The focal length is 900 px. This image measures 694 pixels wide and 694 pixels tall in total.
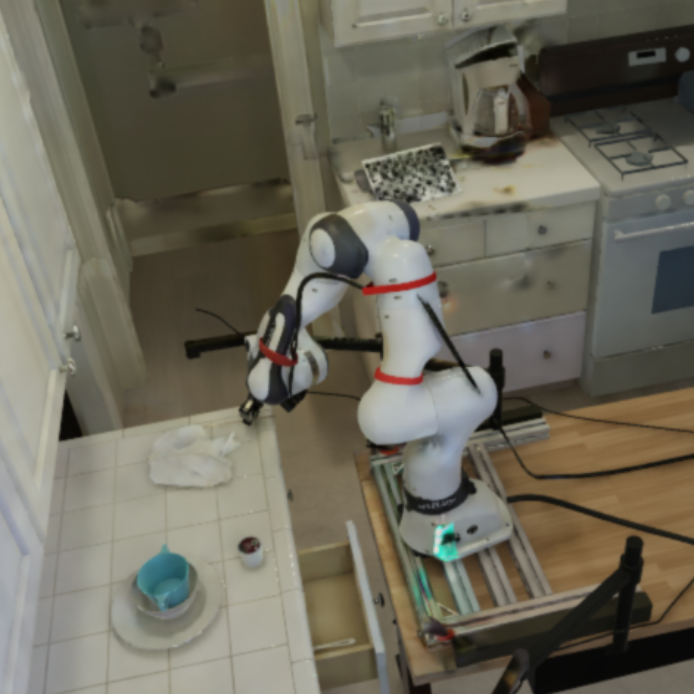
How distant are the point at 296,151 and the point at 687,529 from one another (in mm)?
2020

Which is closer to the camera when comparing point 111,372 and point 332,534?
point 332,534

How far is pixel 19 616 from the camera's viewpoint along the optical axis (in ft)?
3.50

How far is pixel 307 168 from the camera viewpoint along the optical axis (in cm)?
332.8

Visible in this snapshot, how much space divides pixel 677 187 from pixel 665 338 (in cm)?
61.4

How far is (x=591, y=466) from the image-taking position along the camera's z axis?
1978 mm

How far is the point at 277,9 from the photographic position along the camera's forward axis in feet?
9.74

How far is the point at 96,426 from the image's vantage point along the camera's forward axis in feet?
10.94

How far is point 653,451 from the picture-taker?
2.00 meters

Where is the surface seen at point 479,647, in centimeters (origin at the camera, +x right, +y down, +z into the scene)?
(23.7, 53.8, 159.7)

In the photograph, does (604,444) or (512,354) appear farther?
(512,354)

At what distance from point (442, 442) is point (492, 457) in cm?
43.2

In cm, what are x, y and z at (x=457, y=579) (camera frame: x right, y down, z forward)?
(21.6, 45.4, 174.2)

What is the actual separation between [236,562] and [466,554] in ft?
1.50

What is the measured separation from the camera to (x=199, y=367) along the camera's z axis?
383.6 cm

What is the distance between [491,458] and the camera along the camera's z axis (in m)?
2.03

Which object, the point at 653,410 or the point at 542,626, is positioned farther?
the point at 653,410
